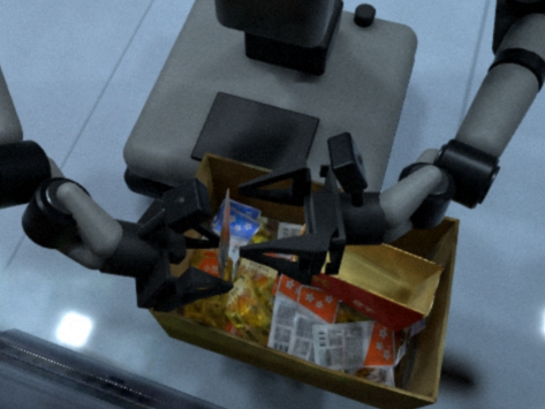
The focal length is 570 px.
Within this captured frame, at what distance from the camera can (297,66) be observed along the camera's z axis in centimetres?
107.3

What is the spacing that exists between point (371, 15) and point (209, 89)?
350mm

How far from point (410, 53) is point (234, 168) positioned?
50.7 cm

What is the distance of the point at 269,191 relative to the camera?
0.632 m

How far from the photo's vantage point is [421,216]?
1.991ft

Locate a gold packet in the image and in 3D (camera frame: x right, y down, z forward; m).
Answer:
[250,315], at (-0.033, 0.166, 0.862)

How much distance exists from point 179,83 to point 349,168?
0.651m

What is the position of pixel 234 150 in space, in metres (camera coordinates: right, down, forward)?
(-0.068, -0.097, 1.011)

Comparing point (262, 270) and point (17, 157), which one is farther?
point (262, 270)

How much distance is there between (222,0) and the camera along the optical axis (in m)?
0.799

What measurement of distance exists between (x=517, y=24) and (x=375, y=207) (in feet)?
1.082

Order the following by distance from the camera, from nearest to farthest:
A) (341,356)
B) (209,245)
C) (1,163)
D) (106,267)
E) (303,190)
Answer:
(1,163) < (106,267) < (303,190) < (209,245) < (341,356)

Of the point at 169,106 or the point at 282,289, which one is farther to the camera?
the point at 169,106

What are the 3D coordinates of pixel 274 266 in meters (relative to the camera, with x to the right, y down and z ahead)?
(0.002, 0.063, 0.578)

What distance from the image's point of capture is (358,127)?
41.03 inches

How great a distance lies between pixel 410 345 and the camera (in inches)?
34.12

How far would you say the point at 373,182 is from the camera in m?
1.009

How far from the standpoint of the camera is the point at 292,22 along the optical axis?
2.617ft
